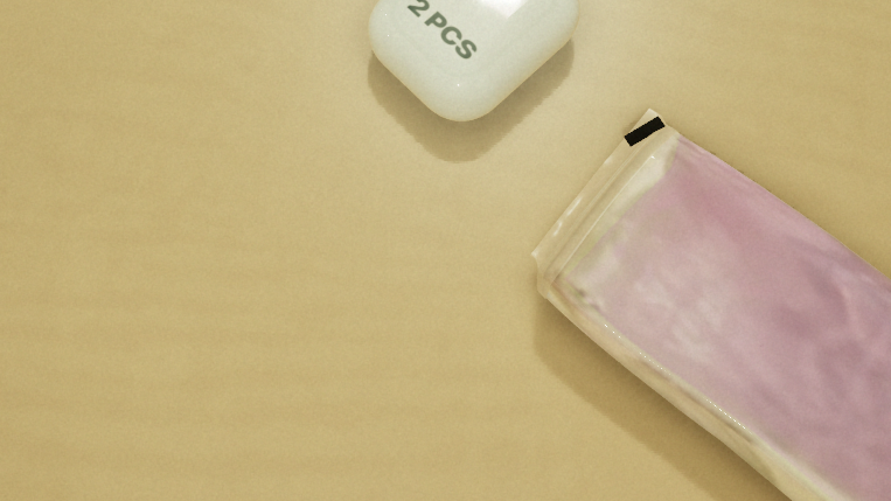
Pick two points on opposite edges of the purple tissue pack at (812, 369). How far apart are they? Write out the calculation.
Actual size ≈ 5.5 cm
Opposite edges: (744, 459), (884, 274)
Size in pixels = √((884 - 744)² + (459 - 274)²) = 232 px
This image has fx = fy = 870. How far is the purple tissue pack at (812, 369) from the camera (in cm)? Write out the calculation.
Distance = focal length · actual size / size in pixels = 870 · 5.5 / 232 = 20.6 cm
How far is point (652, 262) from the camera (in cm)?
20.1
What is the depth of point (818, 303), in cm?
19.7
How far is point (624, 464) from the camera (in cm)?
20.6
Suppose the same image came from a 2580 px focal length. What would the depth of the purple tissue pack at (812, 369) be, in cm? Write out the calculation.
Distance = focal length · actual size / size in pixels = 2580 · 5.5 / 232 = 61.2 cm
